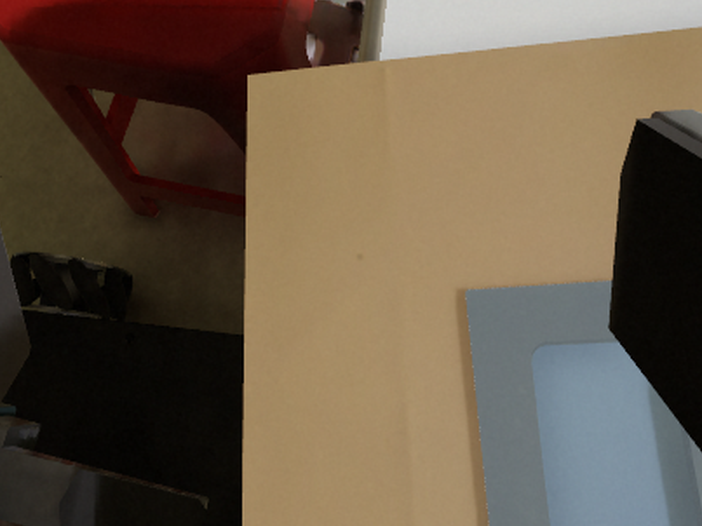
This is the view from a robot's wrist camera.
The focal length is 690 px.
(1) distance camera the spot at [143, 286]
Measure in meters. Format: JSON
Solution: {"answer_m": 0.989}
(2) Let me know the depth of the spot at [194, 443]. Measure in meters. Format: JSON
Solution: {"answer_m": 0.674}
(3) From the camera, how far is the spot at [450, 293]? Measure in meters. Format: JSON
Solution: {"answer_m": 0.172}
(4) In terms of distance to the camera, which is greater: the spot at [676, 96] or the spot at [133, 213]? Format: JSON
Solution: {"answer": "spot at [133, 213]"}
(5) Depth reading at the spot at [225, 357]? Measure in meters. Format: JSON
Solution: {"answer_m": 0.688}
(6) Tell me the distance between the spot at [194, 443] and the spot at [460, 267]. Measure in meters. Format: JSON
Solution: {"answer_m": 0.558}
